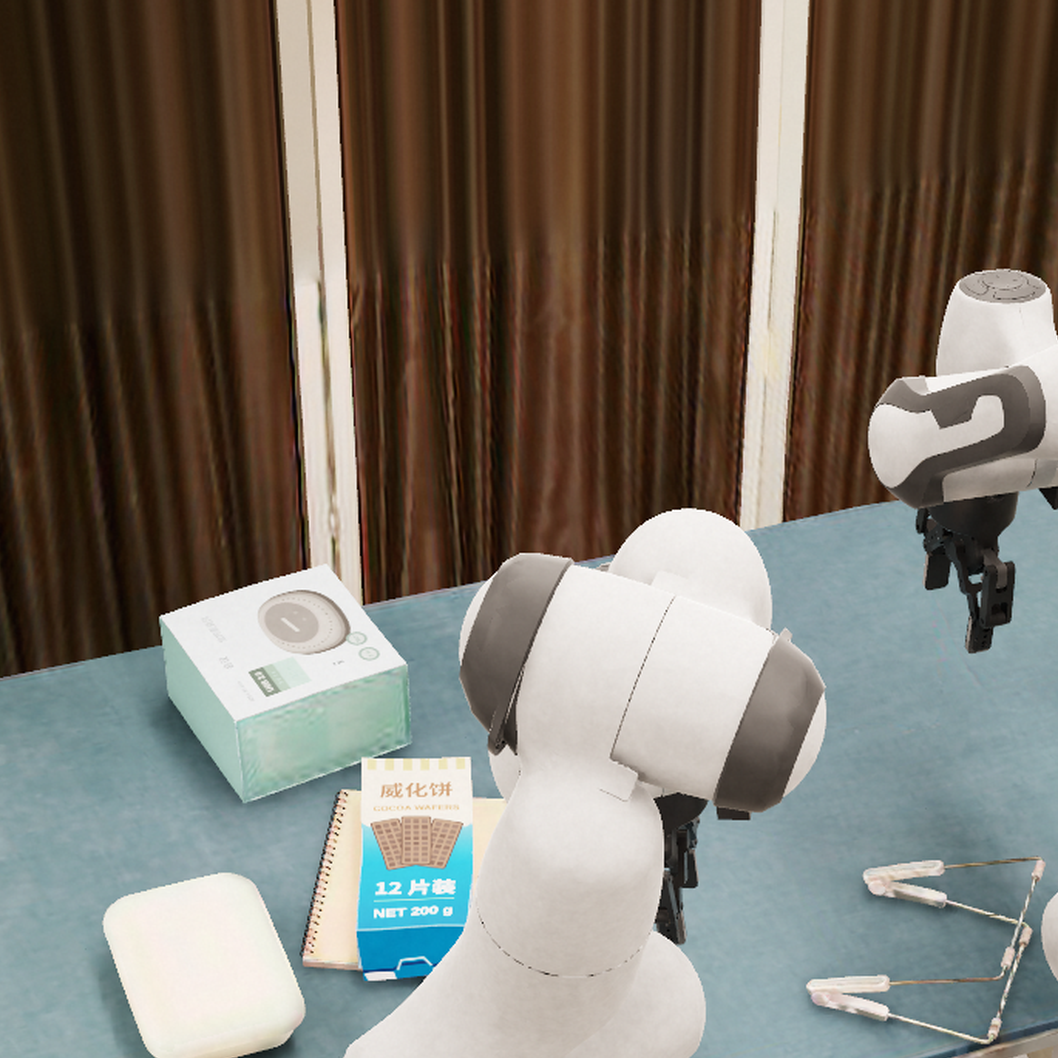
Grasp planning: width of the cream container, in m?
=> 0.13 meters
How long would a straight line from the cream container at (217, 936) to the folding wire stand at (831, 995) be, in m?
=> 0.51 meters
